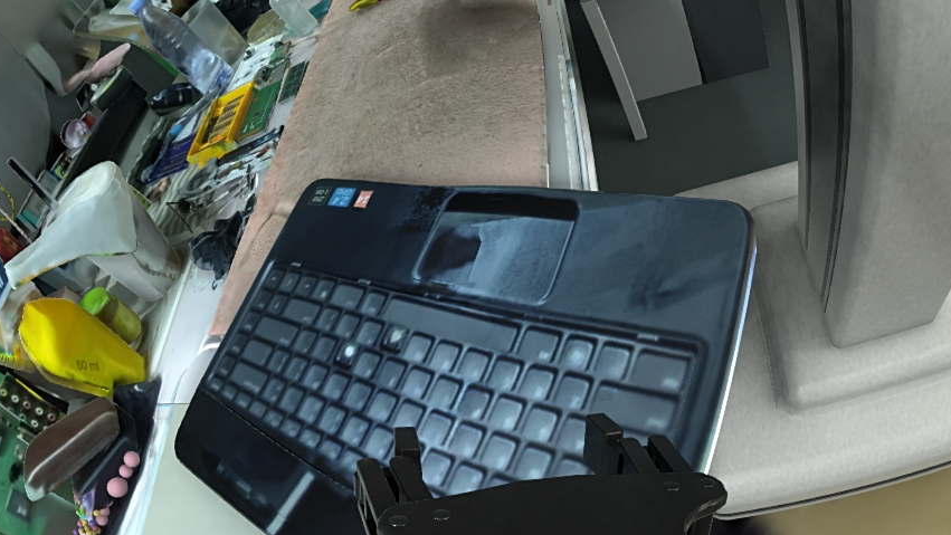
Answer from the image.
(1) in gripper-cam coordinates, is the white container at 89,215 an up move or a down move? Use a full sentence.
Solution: Seen from the hand camera, aiming at the white container at 89,215 calls for a shift up.
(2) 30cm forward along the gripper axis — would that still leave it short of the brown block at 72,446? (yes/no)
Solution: No.
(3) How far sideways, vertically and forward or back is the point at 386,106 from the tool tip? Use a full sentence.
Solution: Getting the fingertips onto the point at 386,106 requires moving 3.5cm left, 18.0cm up and 32.8cm forward.
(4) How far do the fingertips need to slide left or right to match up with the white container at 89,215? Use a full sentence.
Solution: Centering the tool tip on the white container at 89,215 calls for a sideways translation of 30.1cm left.
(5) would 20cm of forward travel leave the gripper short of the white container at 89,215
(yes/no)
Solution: Yes.
